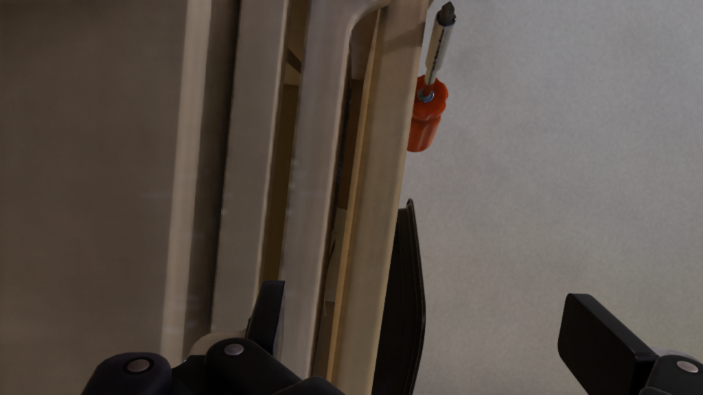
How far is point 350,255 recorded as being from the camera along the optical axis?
0.843 ft

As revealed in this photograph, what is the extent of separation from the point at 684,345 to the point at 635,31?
516 millimetres

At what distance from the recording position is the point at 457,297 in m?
0.818

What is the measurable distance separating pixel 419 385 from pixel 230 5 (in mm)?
744

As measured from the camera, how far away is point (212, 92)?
23.3 centimetres

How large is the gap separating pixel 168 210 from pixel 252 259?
4.5cm

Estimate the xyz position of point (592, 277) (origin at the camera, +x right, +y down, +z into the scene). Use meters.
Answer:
(0.391, 0.130, 0.816)

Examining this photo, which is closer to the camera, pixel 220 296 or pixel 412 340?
pixel 220 296

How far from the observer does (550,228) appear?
31.80 inches

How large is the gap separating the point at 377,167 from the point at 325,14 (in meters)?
0.076

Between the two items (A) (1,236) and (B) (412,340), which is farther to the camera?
(B) (412,340)

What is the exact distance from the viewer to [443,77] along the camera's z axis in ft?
2.571

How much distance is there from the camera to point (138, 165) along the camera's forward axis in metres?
0.230

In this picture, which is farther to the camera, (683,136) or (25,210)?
(683,136)

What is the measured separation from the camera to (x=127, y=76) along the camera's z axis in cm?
22.4

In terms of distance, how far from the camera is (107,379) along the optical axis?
9.5 cm

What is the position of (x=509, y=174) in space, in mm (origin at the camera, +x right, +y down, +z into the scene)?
(251, -37, 799)
